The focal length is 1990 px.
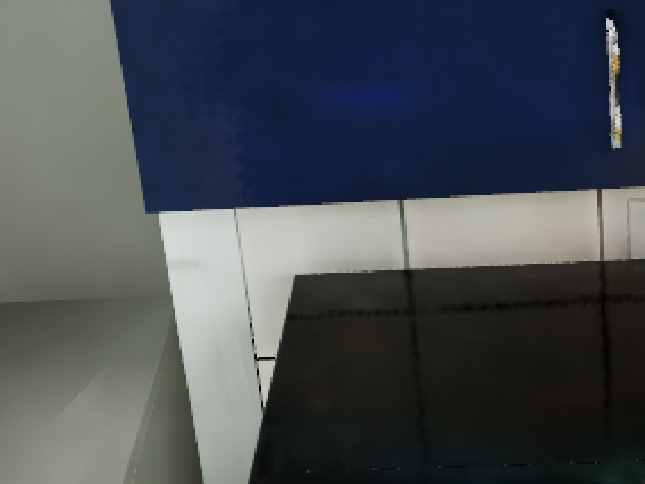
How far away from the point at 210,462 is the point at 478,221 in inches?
16.67

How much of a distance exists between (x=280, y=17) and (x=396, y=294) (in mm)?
490

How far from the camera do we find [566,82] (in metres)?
1.560

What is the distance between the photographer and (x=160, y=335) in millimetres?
2880

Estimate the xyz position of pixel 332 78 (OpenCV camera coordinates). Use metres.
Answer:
(0.008, -0.128, 1.575)

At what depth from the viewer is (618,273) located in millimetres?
1965

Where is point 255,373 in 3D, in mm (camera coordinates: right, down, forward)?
(-72, 142, 2149)

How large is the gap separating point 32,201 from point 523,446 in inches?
54.04

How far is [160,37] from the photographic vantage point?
1.571 metres

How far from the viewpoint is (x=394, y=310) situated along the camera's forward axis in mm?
1949

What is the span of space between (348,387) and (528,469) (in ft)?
0.716

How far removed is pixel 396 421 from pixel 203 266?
1.296 feet

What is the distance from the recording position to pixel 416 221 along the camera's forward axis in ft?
6.708

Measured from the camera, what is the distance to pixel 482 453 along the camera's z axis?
171.4cm

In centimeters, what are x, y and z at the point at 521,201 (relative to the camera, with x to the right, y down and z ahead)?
(20.2, -4.2, 202.4)

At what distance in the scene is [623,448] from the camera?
5.568 feet

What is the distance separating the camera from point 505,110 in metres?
1.575
